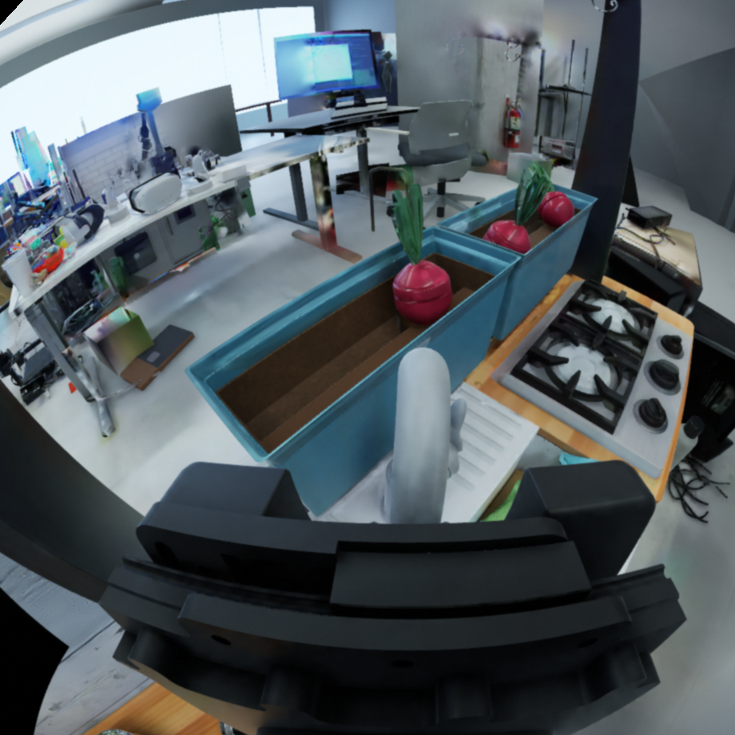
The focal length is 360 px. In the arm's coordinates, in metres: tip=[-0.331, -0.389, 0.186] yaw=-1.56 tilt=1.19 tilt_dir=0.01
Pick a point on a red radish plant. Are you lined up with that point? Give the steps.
Red radish plant: pixel (431, 293)
Where the gripper would land, going straight down: (408, 585)
Gap right in the image ≈ 0.017 m
Gap up in the image ≈ 0.182 m
Image right, in the arm's axes = (cos(yaw), sin(yaw)) = (cos(-1.56), sin(-1.56)) = (0.011, -1.000)
Image up, in the arm's axes = (-sin(yaw), cos(yaw)) = (1.000, 0.011)
Move = gap right * image right + gap up * image up = 0.017 * (0.011, -1.000) + 0.182 * (1.000, 0.011) = (0.182, -0.015) m
Target = tip + move = (-0.331, -0.389) + (0.182, -0.015) = (-0.149, -0.404) m
Distance to move = sqrt(0.182^2 + (-0.015)^2) = 0.183 m
Lined up (within 0.02 m)? 0.183 >= 0.02, so no
